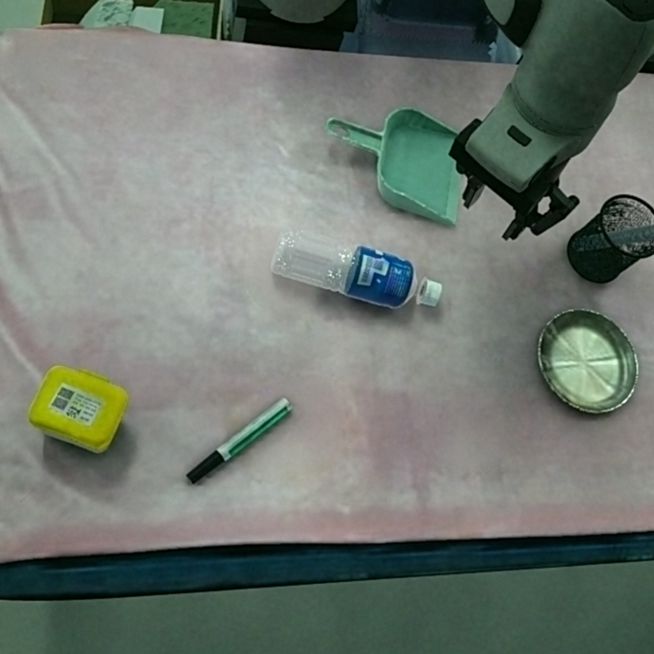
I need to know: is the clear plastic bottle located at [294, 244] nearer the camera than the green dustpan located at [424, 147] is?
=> Yep.
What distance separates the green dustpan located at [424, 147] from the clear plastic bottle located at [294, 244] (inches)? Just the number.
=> 11.0
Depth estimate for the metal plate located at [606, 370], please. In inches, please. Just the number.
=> 42.1
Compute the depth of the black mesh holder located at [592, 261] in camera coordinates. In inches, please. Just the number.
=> 44.1
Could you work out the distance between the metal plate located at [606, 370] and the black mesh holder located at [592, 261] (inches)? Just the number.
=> 6.1
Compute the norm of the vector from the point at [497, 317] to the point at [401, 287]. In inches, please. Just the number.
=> 6.2
